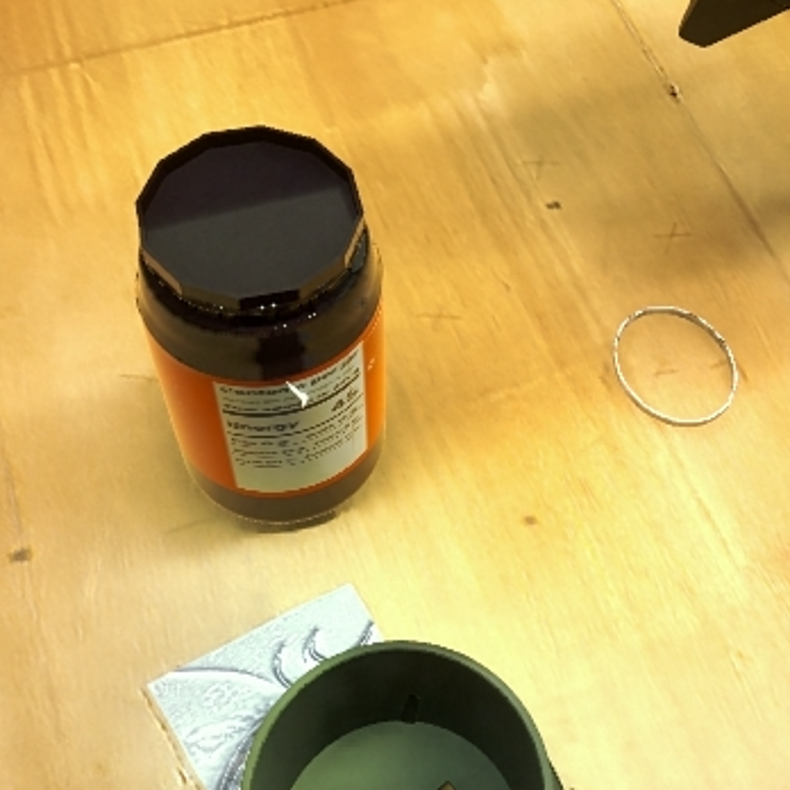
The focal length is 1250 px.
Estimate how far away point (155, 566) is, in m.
0.412
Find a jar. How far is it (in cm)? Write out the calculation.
Position in the image: (250, 255)
Endpoints: (143, 328), (383, 321)
Apparent size = sqrt((383 - 143)^2 + (328 - 321)^2) = 240 px
Real size: about 6.7 cm
Depth = focal length * real size / apparent size = 1250 * 6.7 / 240 = 34.9 cm
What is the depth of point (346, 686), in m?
0.346
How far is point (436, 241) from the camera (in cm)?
49.7
